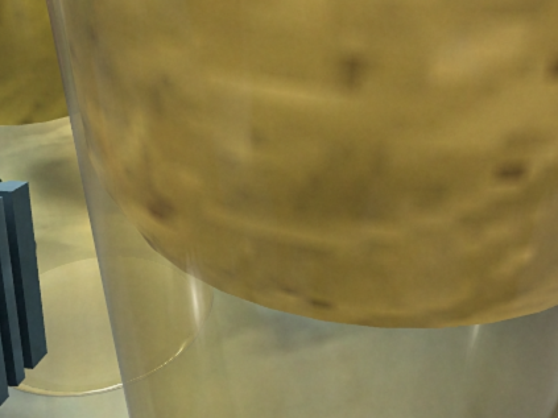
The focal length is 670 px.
What's the camera's distance to pixel (5, 274)? Round it. Reply in plain English.
Relative to the camera, pixel (5, 274) sits at a depth of 8 centimetres.
Compute the norm of the vector from pixel (5, 274) to pixel (15, 199). Round it. Reply in plain English.
The real-world distance between pixel (5, 274) and pixel (15, 199) is approximately 1 centimetre.
depth from camera for pixel (15, 223)
Round it. Reply in plain English.
Pixel (15, 223) has a depth from the camera of 8 centimetres.
